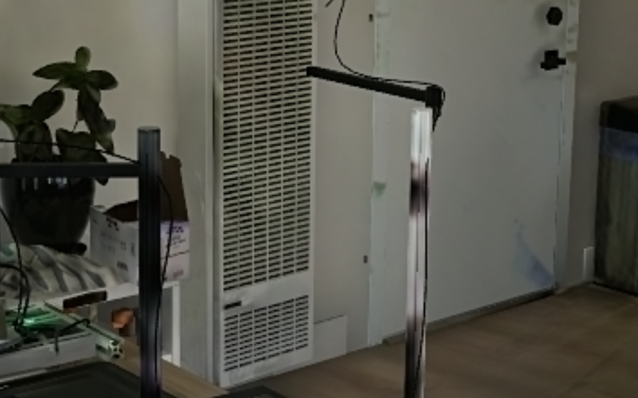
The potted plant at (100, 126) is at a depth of 3.8 m.
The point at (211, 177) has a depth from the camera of 4.4 m.
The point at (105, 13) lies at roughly 4.2 m from the camera.
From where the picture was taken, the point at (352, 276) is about 5.1 m away.
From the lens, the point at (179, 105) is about 4.4 m away.
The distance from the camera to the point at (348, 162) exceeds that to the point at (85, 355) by 2.0 m.
